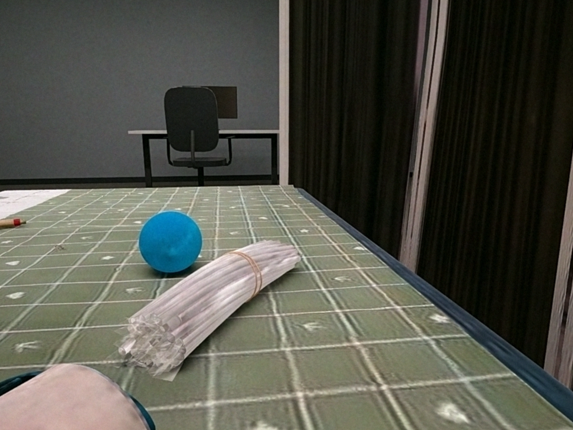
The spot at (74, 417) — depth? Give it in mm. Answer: About 85 millimetres.
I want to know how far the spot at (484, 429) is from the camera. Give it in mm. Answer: 205 millimetres from the camera.
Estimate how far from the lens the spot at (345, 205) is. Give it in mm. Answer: Maybe 1140 millimetres.
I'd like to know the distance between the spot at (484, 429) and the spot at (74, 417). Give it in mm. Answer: Looks like 198 millimetres.
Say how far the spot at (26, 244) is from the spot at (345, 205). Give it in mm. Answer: approx 795 millimetres
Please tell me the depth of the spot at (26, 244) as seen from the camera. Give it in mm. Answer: 521 millimetres, roughly.
